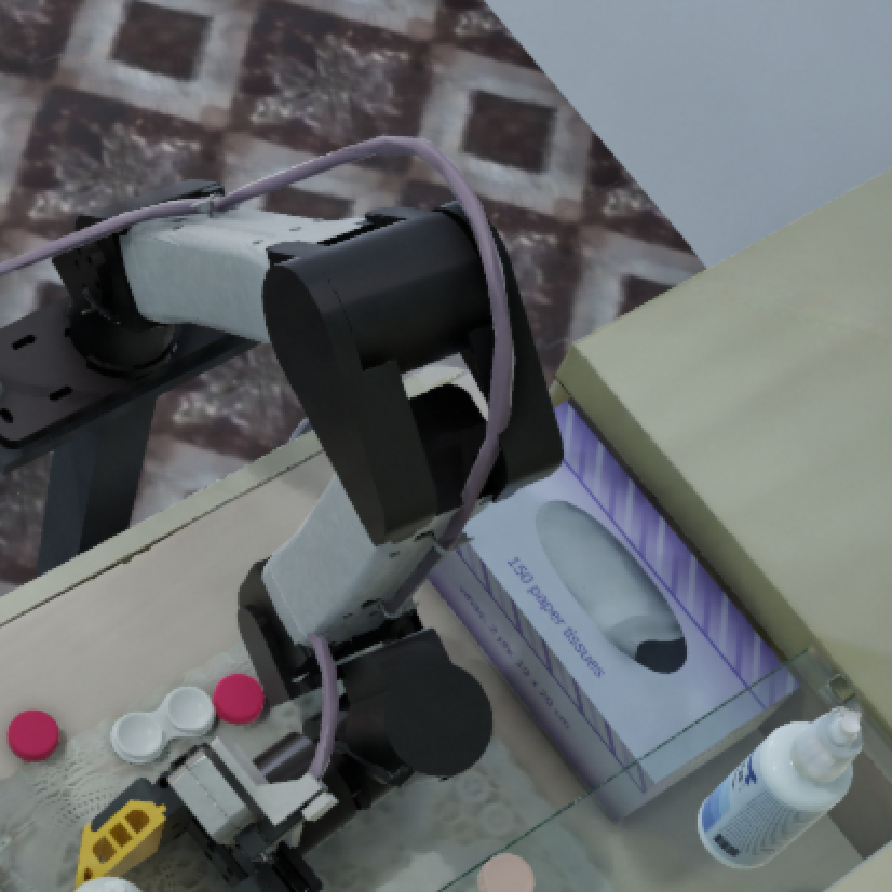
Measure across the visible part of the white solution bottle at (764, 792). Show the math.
Actual size ≈ 4.2 cm
Edges: (738, 766), (803, 831)
Size in the image = √((803 − 738)² + (831 − 766)²) = 92 px
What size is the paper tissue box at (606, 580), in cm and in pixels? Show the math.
Actual size ≈ 9.8 cm
Edges: (547, 501), (650, 638)
Size in the image = √((650 − 547)² + (638 − 501)²) = 171 px
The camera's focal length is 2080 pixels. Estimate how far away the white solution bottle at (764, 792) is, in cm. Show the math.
Depth = focal length × actual size ÷ size in the image = 2080 × 4.2 ÷ 92 = 95.0 cm
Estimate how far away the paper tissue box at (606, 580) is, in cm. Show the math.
Depth = focal length × actual size ÷ size in the image = 2080 × 9.8 ÷ 171 = 119.2 cm
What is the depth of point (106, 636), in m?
1.17
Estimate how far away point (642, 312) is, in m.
1.19
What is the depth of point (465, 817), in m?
1.15
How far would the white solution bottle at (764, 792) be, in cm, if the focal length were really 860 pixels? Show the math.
Depth = focal length × actual size ÷ size in the image = 860 × 4.2 ÷ 92 = 39.3 cm
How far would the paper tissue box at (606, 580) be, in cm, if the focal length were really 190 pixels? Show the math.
Depth = focal length × actual size ÷ size in the image = 190 × 9.8 ÷ 171 = 10.9 cm
